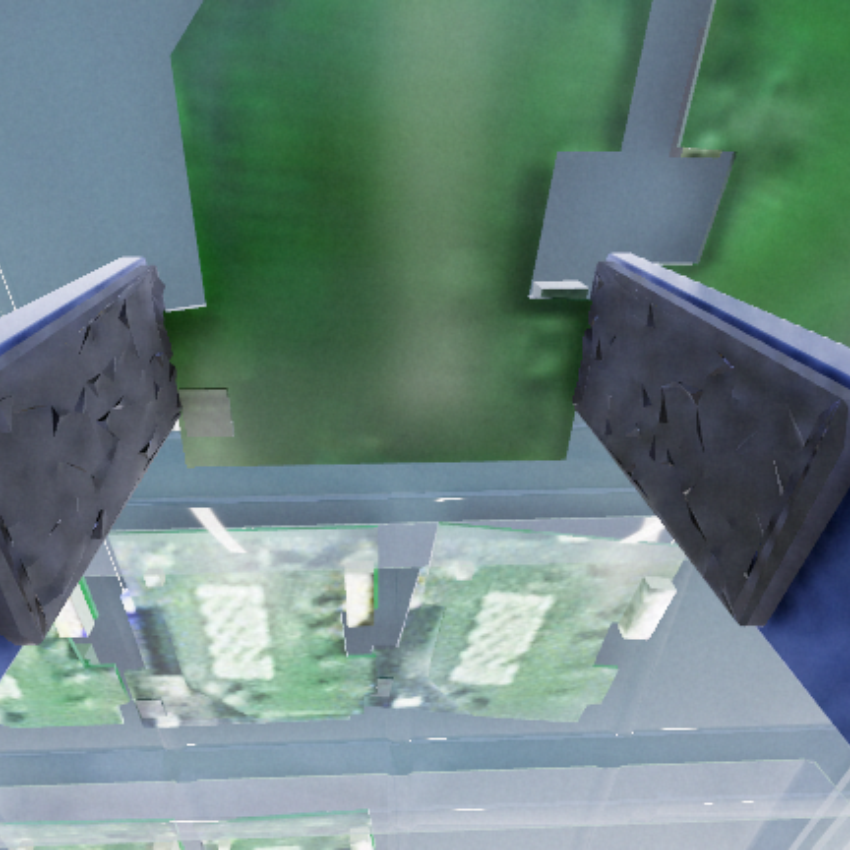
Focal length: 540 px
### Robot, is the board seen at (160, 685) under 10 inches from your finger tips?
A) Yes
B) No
A) Yes

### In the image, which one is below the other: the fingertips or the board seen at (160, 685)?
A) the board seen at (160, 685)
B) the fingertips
A) the board seen at (160, 685)

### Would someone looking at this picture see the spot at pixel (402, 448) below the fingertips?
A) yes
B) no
A) yes

